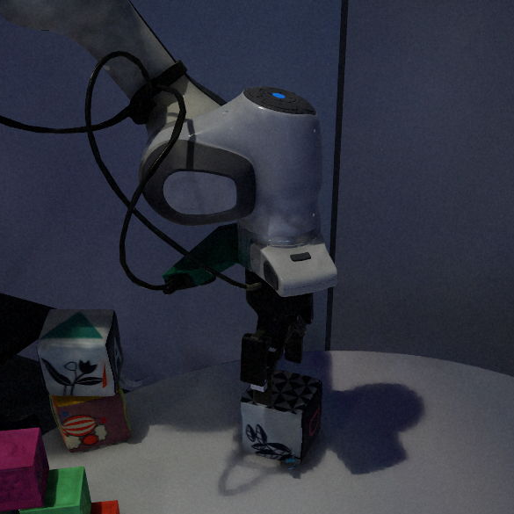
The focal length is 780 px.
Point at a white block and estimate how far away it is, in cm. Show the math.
Pixel: (87, 352)
Edges: (93, 309), (93, 396)
Size in pixels = 396 - 309 = 87 px
Real size ≈ 10.4 cm
Distance from the camera = focal length * real size / size in pixels = 780 * 10.4 / 87 = 93.2 cm
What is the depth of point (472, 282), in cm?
162.3
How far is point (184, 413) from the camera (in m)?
1.026
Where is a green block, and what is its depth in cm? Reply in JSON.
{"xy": [59, 508], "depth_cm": 73.7}
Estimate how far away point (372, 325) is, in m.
1.775
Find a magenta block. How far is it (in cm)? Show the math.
Pixel: (20, 465)
Edges: (4, 430), (13, 510)
Size in pixels = sqrt((13 - 4)^2 + (510 - 430)^2) = 81 px
Real size ≈ 7.6 cm
Distance from the camera = focal length * real size / size in pixels = 780 * 7.6 / 81 = 73.2 cm
